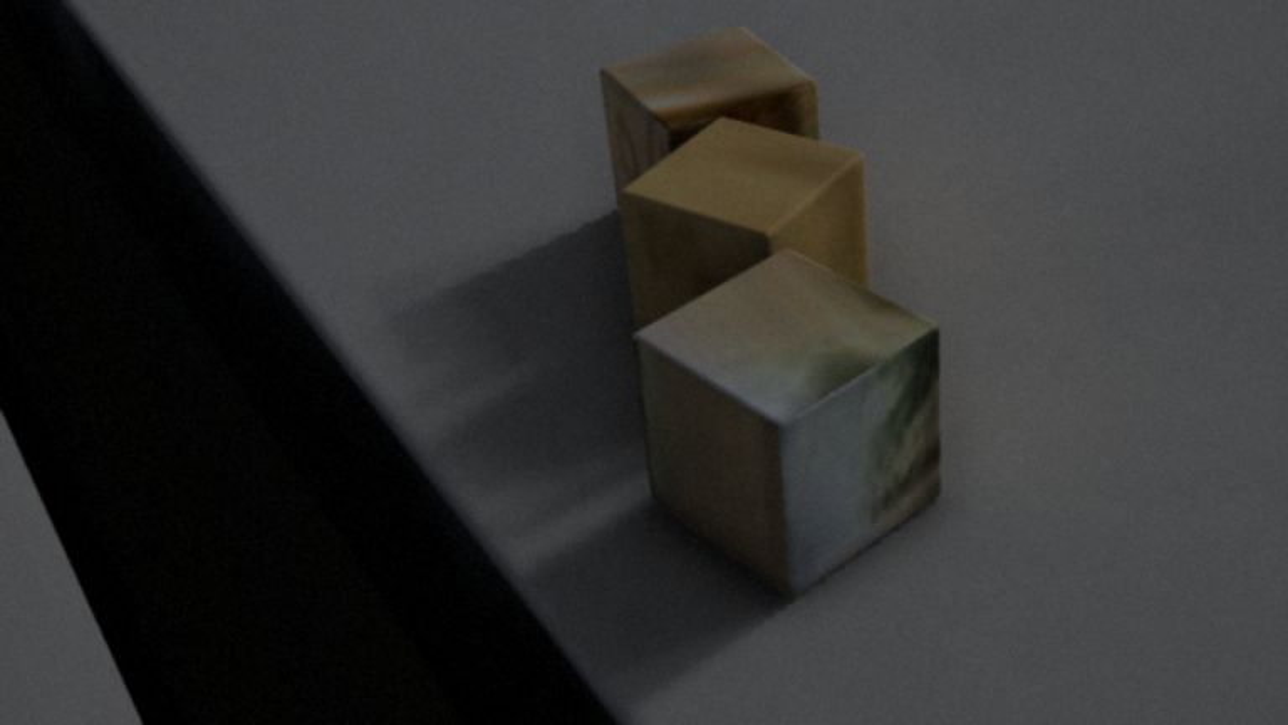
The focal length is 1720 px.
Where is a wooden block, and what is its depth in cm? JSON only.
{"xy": [789, 396], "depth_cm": 22.9}
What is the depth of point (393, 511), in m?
0.315
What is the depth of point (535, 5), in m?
0.418
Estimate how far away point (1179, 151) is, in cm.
33.0
